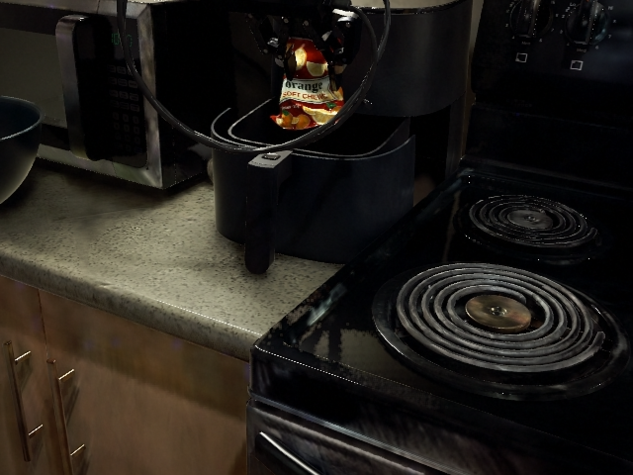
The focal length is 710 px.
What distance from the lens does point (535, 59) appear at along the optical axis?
3.096ft

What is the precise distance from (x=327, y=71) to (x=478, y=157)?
29.5 cm

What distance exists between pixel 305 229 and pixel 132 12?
0.371 metres

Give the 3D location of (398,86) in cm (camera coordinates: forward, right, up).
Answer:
(90.5, 10.4, 19.2)

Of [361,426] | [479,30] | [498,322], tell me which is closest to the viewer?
[361,426]

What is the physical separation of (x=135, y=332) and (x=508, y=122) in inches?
22.90

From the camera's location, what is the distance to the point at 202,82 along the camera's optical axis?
41.26 inches

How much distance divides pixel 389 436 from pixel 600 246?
1.324ft

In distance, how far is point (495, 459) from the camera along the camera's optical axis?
0.512 meters

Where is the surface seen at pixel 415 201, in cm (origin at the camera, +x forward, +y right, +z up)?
(104.0, 14.5, 5.3)

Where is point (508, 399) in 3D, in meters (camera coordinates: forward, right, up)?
(0.562, 0.152, -0.128)

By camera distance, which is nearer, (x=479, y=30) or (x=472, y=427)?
(x=472, y=427)

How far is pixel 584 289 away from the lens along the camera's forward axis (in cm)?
73.3

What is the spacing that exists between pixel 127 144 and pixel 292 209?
1.017 ft

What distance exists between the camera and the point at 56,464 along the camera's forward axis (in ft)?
3.474

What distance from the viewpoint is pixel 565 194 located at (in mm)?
951

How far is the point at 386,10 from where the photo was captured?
0.716 meters

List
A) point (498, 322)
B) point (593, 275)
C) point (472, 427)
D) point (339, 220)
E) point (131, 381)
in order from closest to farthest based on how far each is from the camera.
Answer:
point (472, 427) → point (498, 322) → point (593, 275) → point (339, 220) → point (131, 381)

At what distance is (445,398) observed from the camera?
22.11 inches

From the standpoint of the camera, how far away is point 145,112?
3.215 ft

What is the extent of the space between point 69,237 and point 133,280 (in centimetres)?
15.4

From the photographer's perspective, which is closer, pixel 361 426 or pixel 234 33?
pixel 361 426
